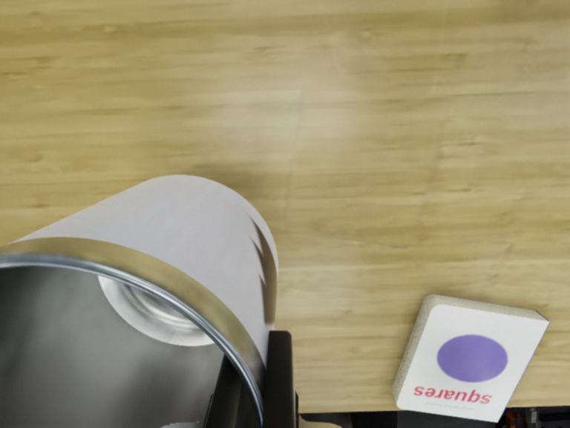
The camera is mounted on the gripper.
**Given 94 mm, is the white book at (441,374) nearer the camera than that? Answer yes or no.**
no

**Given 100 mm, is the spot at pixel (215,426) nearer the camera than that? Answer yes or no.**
yes

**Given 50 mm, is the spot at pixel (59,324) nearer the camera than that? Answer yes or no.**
no

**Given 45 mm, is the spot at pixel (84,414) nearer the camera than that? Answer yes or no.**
no

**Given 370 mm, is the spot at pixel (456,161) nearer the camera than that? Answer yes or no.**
yes

